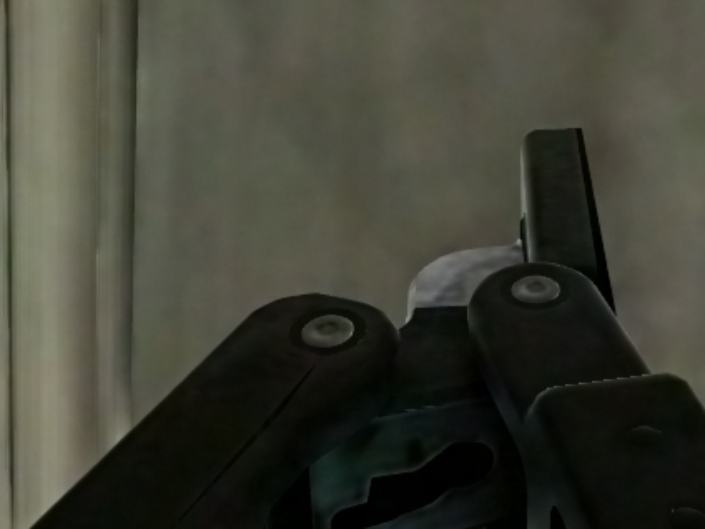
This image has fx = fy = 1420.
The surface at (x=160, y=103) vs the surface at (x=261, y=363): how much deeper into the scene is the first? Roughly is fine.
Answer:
5 inches.
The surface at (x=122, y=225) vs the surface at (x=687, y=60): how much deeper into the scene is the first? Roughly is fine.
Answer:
3 inches.
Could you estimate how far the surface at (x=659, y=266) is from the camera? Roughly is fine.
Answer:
8 inches.
